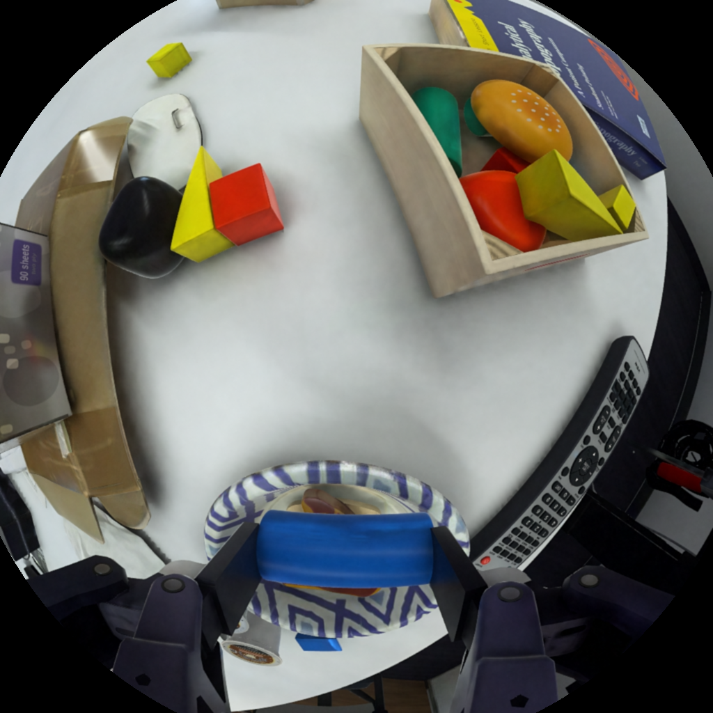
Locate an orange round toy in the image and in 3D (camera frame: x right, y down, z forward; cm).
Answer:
[524,132], at (8.7, -11.6, 8.9)

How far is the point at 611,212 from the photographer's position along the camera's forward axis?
3.20 inches

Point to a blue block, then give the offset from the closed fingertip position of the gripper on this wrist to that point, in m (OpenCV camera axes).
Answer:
(374, 552), offset (0.010, -0.007, -0.010)

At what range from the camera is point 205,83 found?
124 mm

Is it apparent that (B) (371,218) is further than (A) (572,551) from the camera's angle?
No

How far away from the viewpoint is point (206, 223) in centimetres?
10.7

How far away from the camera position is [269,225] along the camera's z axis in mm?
125

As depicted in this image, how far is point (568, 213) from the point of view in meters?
0.082

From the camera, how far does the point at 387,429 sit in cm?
14.6

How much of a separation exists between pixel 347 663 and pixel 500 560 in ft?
0.745

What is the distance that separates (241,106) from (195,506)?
0.286 meters

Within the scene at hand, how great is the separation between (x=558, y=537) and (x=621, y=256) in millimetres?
1636

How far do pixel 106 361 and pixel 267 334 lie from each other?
0.328 ft

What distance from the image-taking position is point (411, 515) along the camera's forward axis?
0.280 ft

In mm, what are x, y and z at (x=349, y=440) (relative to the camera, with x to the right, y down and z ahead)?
(-4, 46, 146)

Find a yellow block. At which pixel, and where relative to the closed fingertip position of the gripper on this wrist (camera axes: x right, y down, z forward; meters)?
[196, 212], offset (-0.075, -0.140, 0.024)

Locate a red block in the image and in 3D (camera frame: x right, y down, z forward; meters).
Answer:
[238, 217], at (-0.054, -0.064, 0.108)

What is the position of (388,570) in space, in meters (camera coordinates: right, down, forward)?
(0.010, 0.068, 0.069)

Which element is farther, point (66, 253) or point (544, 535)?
point (544, 535)

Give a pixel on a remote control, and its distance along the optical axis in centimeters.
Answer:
(529,524), 13.0 centimeters

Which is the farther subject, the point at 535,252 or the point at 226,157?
the point at 226,157

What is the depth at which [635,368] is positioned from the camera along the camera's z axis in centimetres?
12.7
